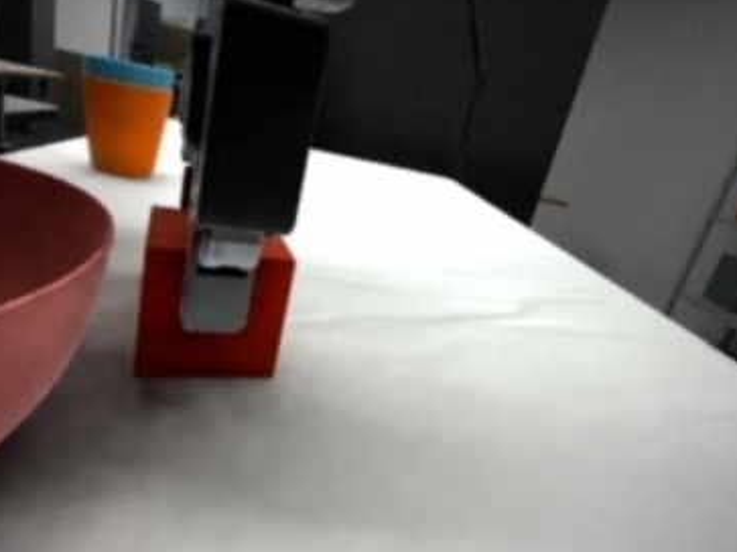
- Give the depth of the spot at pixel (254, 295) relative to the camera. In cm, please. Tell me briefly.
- About 18.6 centimetres from the camera.
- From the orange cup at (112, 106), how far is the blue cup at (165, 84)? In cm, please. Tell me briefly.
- Around 5.1 centimetres.
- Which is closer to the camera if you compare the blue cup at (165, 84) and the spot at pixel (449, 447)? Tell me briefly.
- The spot at pixel (449, 447) is closest.
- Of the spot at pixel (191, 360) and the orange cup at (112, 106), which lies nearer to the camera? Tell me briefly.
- The spot at pixel (191, 360) is closest.
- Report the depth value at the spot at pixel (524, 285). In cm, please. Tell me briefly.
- Looks like 42.8 centimetres.
